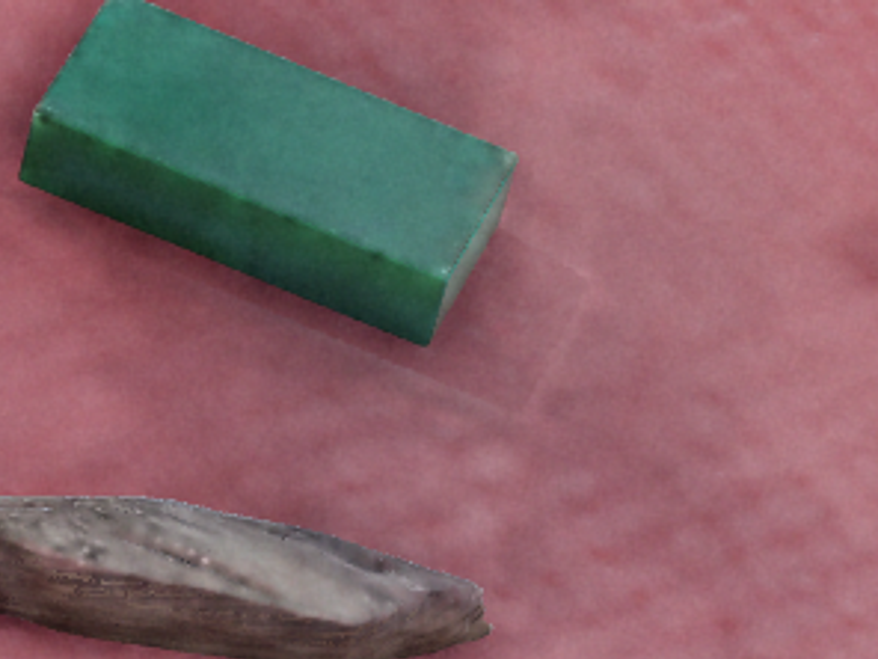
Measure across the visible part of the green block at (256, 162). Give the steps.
True span: about 6.3 cm
Edge pixels: (53, 79), (480, 254)
Apparent span = sqrt((480 - 53)^2 + (254 - 79)^2) = 461 px
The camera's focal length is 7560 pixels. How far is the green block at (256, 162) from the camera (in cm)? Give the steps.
Depth = focal length * true span / apparent span = 7560 * 6.3 / 461 = 103.3 cm
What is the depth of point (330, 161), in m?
1.033
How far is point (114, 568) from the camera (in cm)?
97.6
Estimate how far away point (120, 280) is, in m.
1.031
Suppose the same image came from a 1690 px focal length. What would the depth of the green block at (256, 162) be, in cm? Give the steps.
Depth = focal length * true span / apparent span = 1690 * 6.3 / 461 = 23.1 cm
